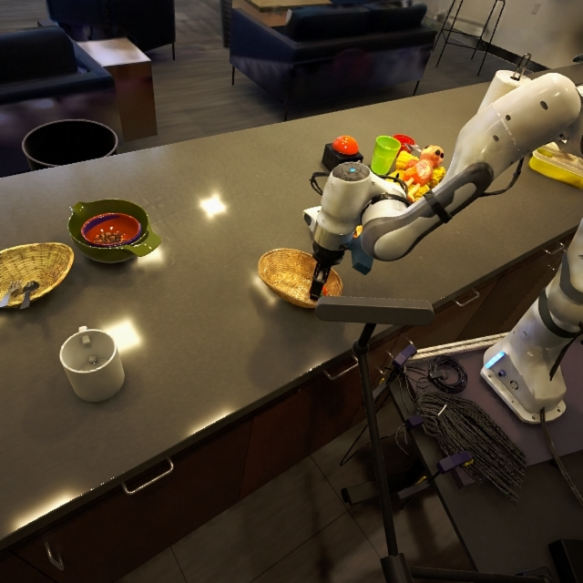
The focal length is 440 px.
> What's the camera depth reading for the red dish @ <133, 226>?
Approx. 1.140 m
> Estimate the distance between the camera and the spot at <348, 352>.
Approx. 1.044 m
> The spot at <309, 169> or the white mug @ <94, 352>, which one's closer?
The white mug @ <94, 352>
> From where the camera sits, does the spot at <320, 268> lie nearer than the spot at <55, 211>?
Yes
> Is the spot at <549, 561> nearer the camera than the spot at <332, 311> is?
No
